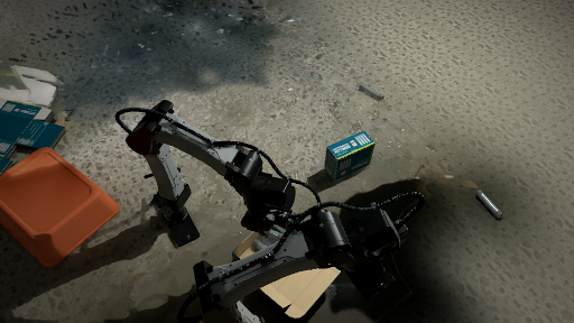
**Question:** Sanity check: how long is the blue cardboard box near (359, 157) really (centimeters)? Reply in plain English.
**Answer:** It's 18 centimetres long.

